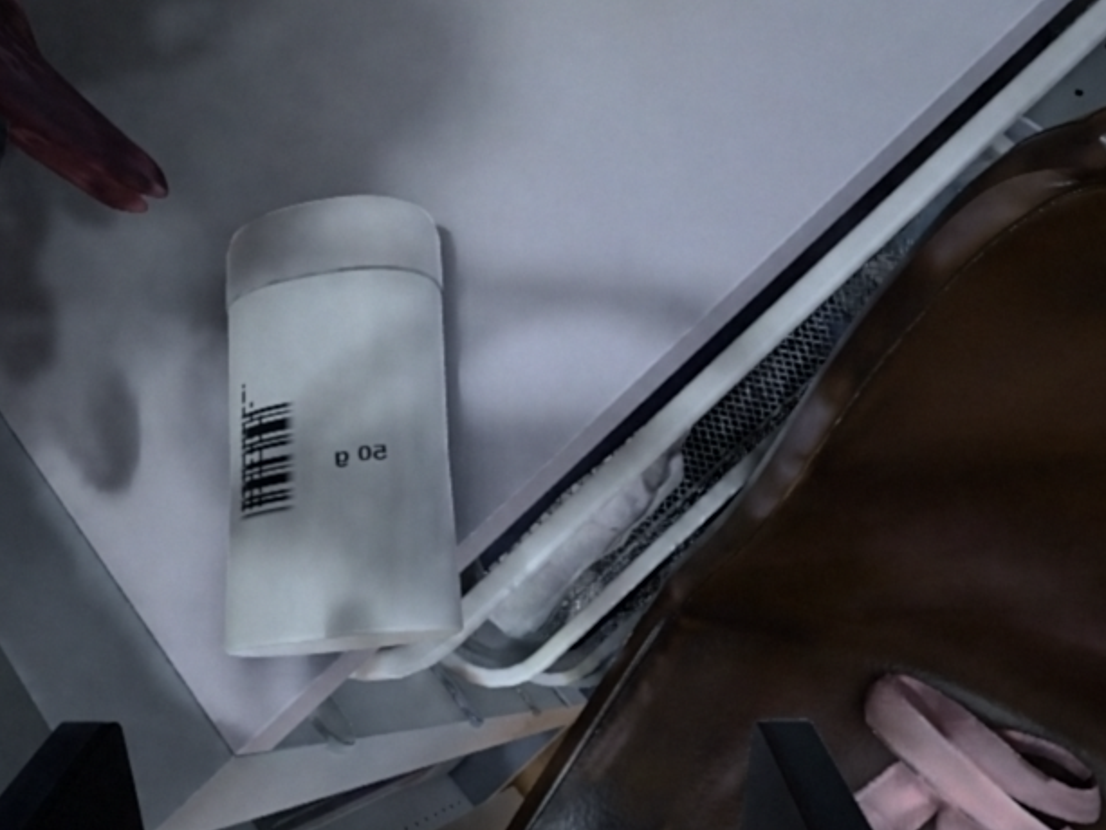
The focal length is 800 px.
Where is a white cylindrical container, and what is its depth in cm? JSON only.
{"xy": [361, 379], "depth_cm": 19.0}
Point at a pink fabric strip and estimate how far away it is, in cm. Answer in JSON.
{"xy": [937, 755], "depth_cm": 53.5}
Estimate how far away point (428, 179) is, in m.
0.24
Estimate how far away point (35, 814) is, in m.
0.08
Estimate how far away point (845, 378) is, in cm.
34.7
